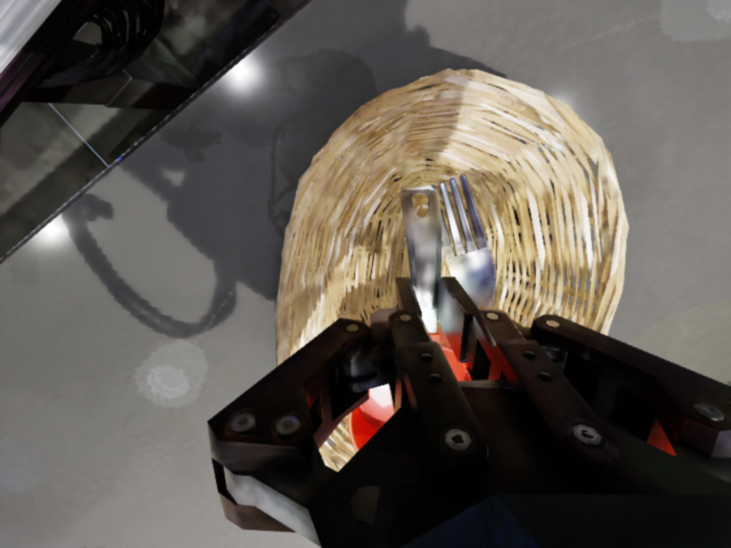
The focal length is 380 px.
depth at the spot at <300, 323> = 19 centimeters
Distance (the spot at <323, 264>, the spot at <300, 323>) = 3 centimeters
depth reading for the wicker basket near <314, 260> = 18 centimeters
